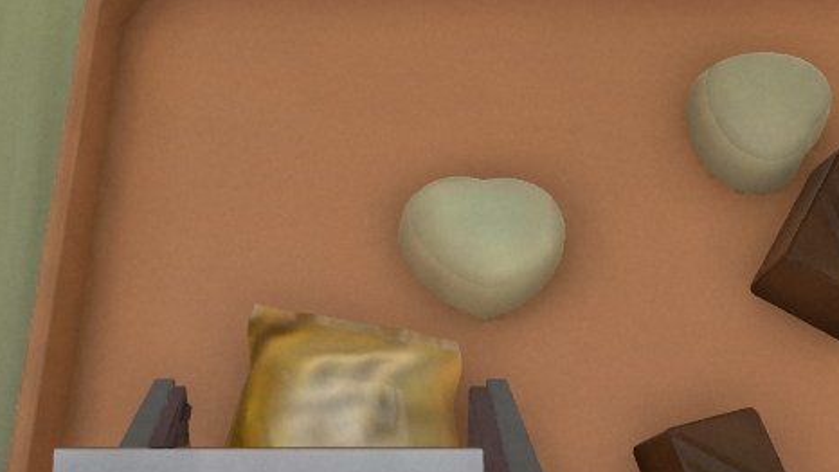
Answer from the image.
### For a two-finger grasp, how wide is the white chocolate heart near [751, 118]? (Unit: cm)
2.8

